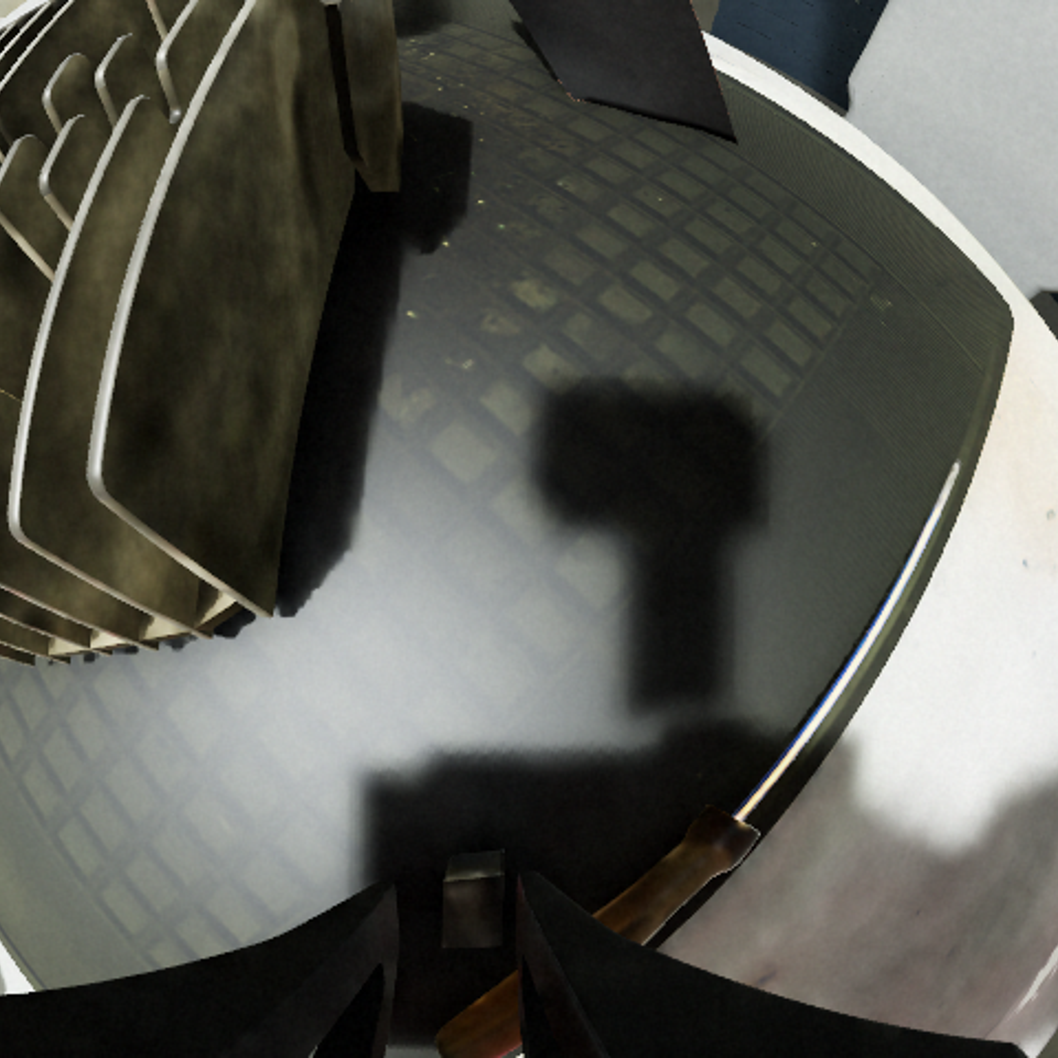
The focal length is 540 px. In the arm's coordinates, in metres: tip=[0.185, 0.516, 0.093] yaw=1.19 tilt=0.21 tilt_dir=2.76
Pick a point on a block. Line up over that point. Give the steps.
Block: at (472, 873)
Going straight down, the gripper lands at: (459, 886)
Error right in the image ≈ 0.001 m
Error up in the image ≈ 0.002 m
Image right, in the arm's axes = (cos(yaw), sin(yaw)) = (cos(1.19), sin(1.19)) = (0.372, 0.928)
Image up, in the arm's axes = (-sin(yaw), cos(yaw)) = (-0.928, 0.372)
Move = error right × image right + error up × image up = 0.001 × (0.372, 0.928) + 0.002 × (-0.928, 0.372) = (-0.001, 0.002) m
New position = tip + move = (0.185, 0.516) + (-0.001, 0.002) = (0.184, 0.518) m
Distance to move = √((-0.001)² + 0.002²) = 0.002 m
Lined up to begin with (within 0.02 m)? 0.002 < 0.02, so yes
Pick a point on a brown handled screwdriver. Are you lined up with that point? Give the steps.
Brown handled screwdriver: at (693, 860)
Going straight down, the gripper lands at: (459, 886)
Error right in the image ≈ 0.044 m
Error up in the image ≈ 0.000 m
Image right, in the arm's axes = (cos(yaw), sin(yaw)) = (cos(1.19), sin(1.19)) = (0.372, 0.928)
Image up, in the arm's axes = (-sin(yaw), cos(yaw)) = (-0.928, 0.372)
Move = error right × image right + error up × image up = 0.044 × (0.372, 0.928) + 0.000 × (-0.928, 0.372) = (0.016, 0.041) m
New position = tip + move = (0.185, 0.516) + (0.016, 0.041) = (0.201, 0.557) m
Distance to move = √(0.016² + 0.041²) = 0.044 m
Lined up (within 0.02 m)? 0.044 ≥ 0.02, so no
